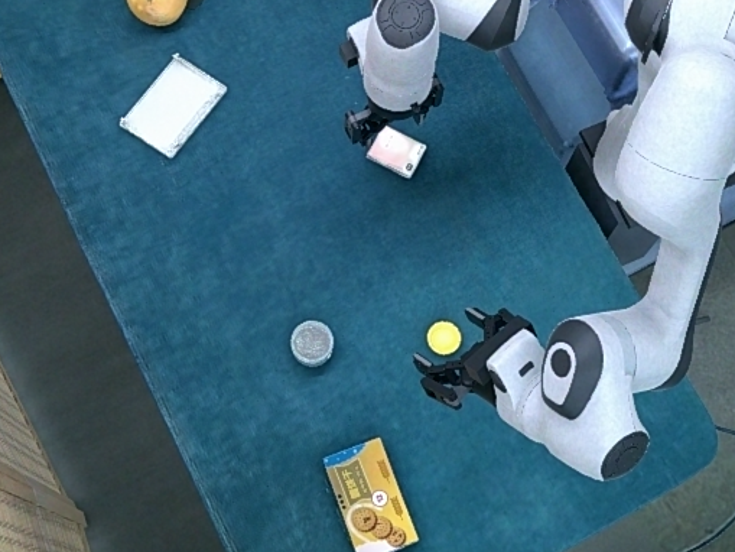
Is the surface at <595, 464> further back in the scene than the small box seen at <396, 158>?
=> No
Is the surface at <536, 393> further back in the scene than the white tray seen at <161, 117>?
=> No
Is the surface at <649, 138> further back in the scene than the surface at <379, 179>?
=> No
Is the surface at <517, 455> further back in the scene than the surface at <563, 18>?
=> No
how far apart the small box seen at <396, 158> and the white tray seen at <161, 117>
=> 0.37 meters
